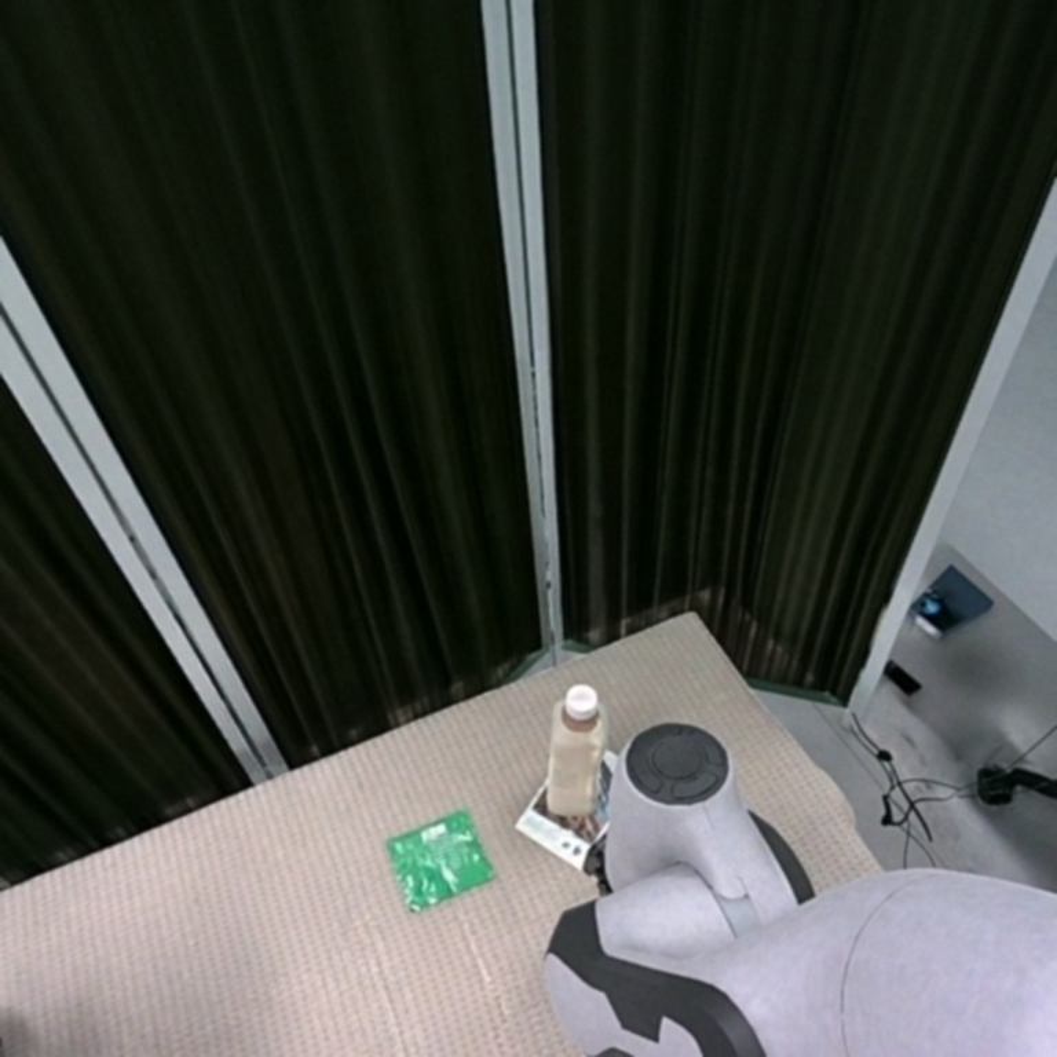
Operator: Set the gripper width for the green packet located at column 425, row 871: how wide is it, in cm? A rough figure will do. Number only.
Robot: 10
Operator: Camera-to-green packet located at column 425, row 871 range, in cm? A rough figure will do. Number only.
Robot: 101
